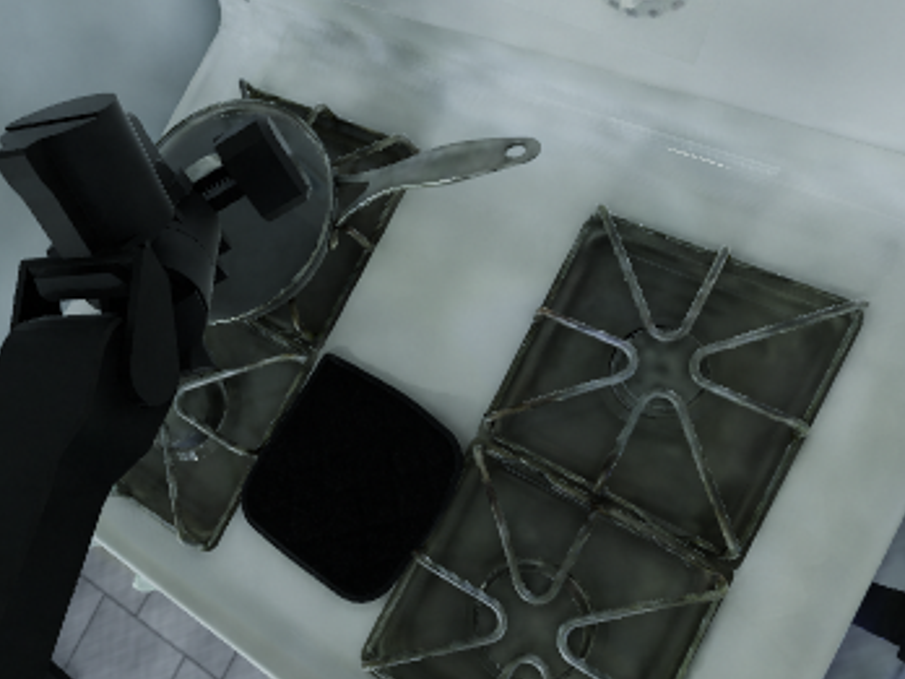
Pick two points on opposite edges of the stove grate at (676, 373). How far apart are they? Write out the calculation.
Physical size ~ 21.3 cm
Endpoints: (541, 307), (805, 436)
Size in the image = sqrt((805 - 541)**2 + (436 - 307)**2) = 294 px
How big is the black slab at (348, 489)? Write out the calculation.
Physical size ~ 17.9 cm
Endpoints: (299, 565), (408, 397)
Size in the image = sqrt((408 - 299)**2 + (565 - 397)**2) = 200 px
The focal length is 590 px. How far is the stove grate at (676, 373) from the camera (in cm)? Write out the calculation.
Distance from the camera = focal length * physical size / size in the image = 590 * 21.3 / 294 = 42.7 cm
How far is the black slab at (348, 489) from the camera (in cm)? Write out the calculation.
Distance from the camera = focal length * physical size / size in the image = 590 * 17.9 / 200 = 52.8 cm
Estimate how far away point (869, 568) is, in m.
0.405
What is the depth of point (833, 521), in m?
0.422
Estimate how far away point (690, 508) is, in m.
0.470
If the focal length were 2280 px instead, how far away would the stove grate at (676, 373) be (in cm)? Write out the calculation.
Distance from the camera = focal length * physical size / size in the image = 2280 * 21.3 / 294 = 165.2 cm
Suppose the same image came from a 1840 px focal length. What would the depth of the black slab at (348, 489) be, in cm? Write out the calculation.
Distance from the camera = focal length * physical size / size in the image = 1840 * 17.9 / 200 = 164.7 cm
